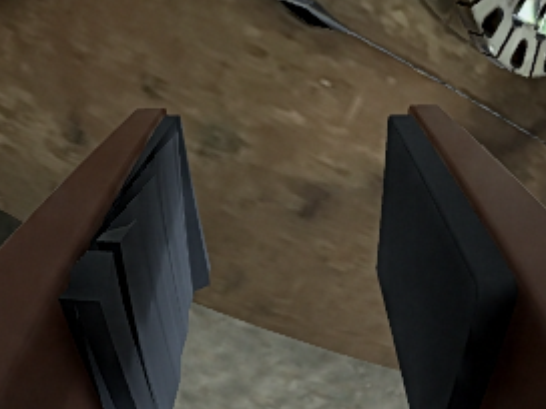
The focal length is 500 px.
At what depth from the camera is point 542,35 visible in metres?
0.199

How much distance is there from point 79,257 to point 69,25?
207 millimetres

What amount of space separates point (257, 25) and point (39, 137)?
4.63 inches

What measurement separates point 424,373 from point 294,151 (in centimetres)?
19.2

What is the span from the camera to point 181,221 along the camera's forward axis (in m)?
0.064

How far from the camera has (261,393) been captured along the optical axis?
0.838 metres

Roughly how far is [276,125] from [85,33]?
0.099 metres

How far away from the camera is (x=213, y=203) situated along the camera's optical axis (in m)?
0.238

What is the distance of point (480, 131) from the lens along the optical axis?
23.7cm

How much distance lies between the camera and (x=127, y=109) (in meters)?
0.221

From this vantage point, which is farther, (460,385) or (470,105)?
(470,105)

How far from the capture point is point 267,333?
80.0cm

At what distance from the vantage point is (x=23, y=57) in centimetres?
21.0

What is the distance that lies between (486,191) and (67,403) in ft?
0.125

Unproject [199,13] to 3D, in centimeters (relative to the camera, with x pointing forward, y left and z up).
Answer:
(21.1, 3.4, 8.5)

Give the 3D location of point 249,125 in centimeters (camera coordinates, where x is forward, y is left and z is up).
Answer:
(22.8, 1.1, 3.6)

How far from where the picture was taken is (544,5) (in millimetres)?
187

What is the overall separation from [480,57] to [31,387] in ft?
0.805

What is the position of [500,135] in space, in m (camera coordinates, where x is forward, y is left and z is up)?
(0.239, -0.118, 0.034)
